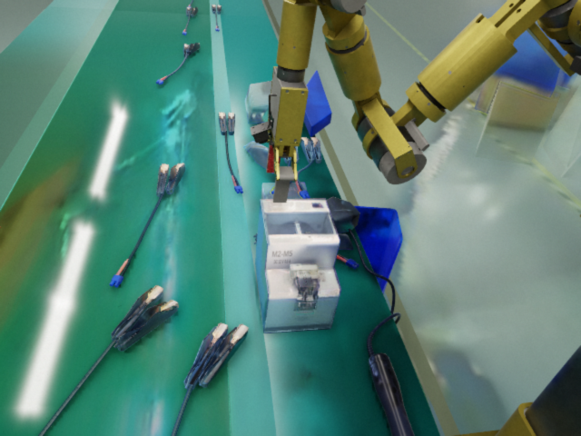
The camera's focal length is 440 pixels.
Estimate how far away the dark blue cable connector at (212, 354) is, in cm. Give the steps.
Real span ≈ 5.2 cm
Opposite edges: (200, 345), (225, 364)
Span in the image = √((225 − 200)² + (364 − 345)²) = 31 px
Depth = focal length × real span / span in the image = 440 × 5.2 / 31 = 73.8 cm
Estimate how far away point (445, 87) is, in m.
0.688
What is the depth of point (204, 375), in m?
0.702
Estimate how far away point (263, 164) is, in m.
1.237
